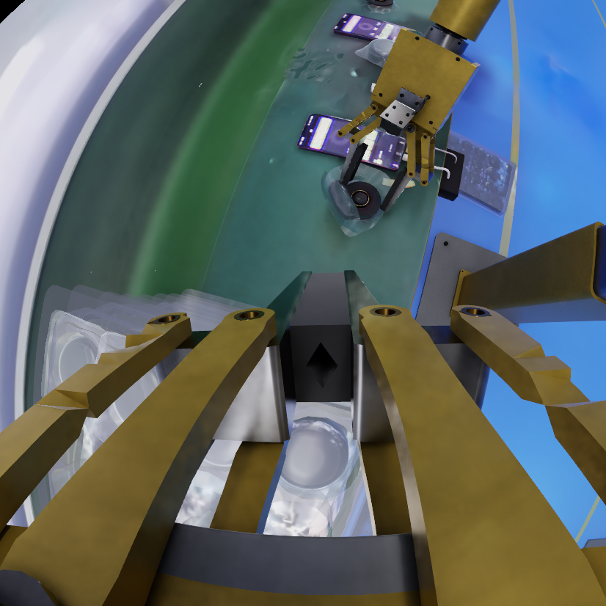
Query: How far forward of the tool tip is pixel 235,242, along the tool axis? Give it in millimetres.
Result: Approx. 310 mm.
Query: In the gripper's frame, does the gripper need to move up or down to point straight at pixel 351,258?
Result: You'd move down.
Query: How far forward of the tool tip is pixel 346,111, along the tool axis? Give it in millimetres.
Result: Approx. 390 mm.
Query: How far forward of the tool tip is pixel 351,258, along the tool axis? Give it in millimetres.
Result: Approx. 302 mm.
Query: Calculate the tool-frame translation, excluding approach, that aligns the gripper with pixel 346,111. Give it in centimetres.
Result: You'd move 1.9 cm to the right and 21.4 cm up.
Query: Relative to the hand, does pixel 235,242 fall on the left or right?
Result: For pixel 235,242, it's left.
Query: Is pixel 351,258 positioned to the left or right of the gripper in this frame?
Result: I'd say right.
